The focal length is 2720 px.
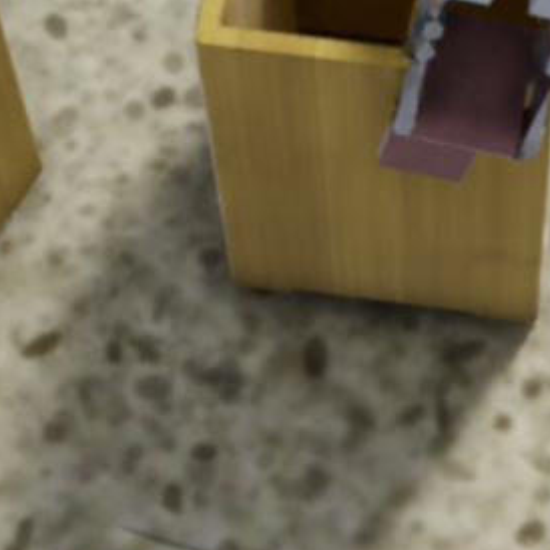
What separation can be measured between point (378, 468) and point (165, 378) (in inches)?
2.55

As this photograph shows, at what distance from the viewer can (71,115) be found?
2.599 ft

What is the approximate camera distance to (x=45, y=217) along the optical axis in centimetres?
77.9

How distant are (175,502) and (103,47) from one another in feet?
0.474

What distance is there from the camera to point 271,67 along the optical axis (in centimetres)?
64.5

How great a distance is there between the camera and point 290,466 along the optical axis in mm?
743

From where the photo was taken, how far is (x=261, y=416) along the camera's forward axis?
74.9 centimetres

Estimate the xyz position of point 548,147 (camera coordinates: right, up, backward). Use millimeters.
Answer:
(67, 31, -660)

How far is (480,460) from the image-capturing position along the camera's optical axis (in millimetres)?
740

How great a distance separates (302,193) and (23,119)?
0.093 m

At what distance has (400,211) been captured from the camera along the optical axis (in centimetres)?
70.5

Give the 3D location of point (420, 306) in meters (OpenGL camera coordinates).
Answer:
(0.041, -0.009, -0.761)

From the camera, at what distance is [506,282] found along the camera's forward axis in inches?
28.86

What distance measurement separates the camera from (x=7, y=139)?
0.748 m

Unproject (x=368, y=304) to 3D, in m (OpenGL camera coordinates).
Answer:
(0.026, -0.008, -0.762)
